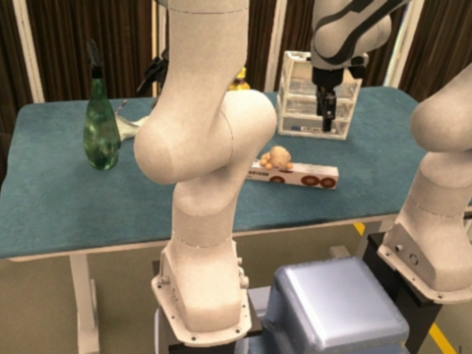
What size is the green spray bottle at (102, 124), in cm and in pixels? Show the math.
Real size: about 24.5 cm
Endpoints: (102, 77), (102, 170)
Apparent size = 170 - 77 = 93 px
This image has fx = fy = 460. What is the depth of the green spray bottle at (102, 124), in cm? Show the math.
Depth = focal length * real size / apparent size = 460 * 24.5 / 93 = 121.2 cm
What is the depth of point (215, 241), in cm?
79.6
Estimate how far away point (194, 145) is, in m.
0.65
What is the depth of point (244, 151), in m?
0.72
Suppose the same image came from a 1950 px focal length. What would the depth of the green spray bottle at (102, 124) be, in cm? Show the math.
Depth = focal length * real size / apparent size = 1950 * 24.5 / 93 = 513.7 cm
